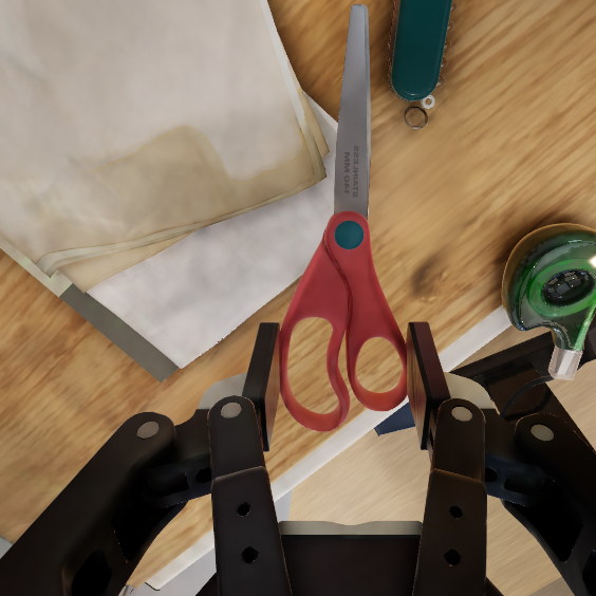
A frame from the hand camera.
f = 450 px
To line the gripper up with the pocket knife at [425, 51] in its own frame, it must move 9 centimetres up.
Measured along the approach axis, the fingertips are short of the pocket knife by 7 centimetres.
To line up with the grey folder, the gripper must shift left.
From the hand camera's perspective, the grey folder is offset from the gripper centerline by 5 centimetres down.
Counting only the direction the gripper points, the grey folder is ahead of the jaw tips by 6 centimetres.
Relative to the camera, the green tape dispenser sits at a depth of 21 centimetres.
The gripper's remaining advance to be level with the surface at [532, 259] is 5 centimetres.
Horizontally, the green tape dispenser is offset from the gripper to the right.
